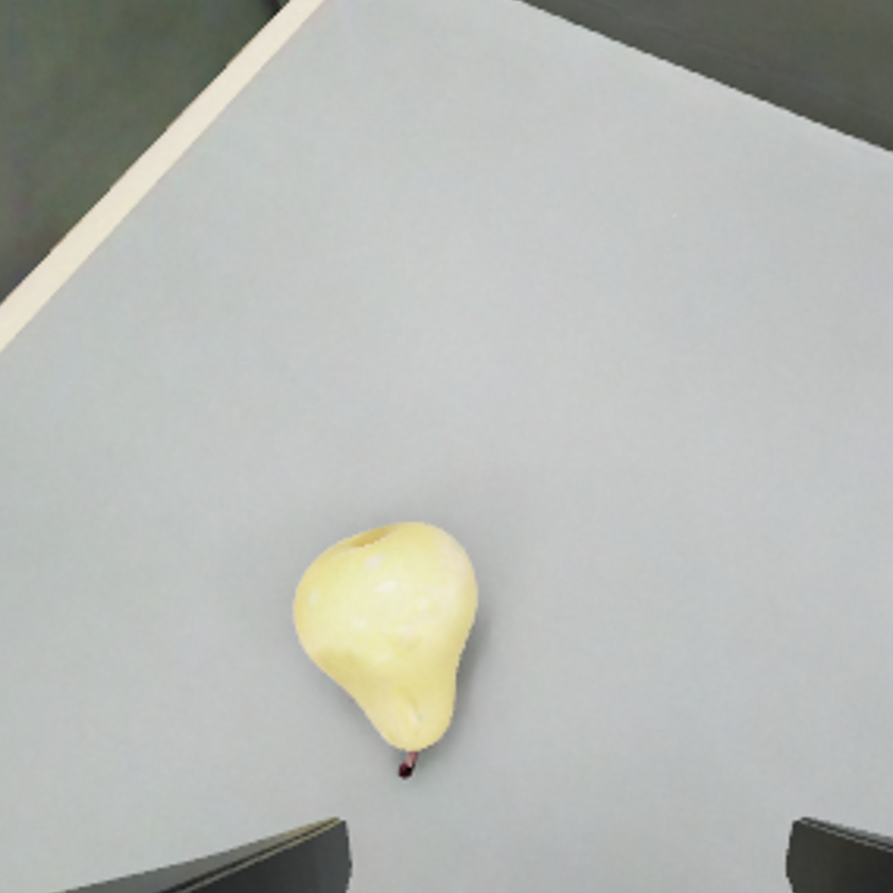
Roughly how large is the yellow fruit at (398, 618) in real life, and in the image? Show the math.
True span ≈ 7.7 cm
Edge pixels: (340, 542), (455, 693)
Apparent span = sqrt((455 - 340)^2 + (693 - 542)^2) = 190 px
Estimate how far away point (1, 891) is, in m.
0.264
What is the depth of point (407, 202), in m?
0.378
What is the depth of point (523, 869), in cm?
26.6
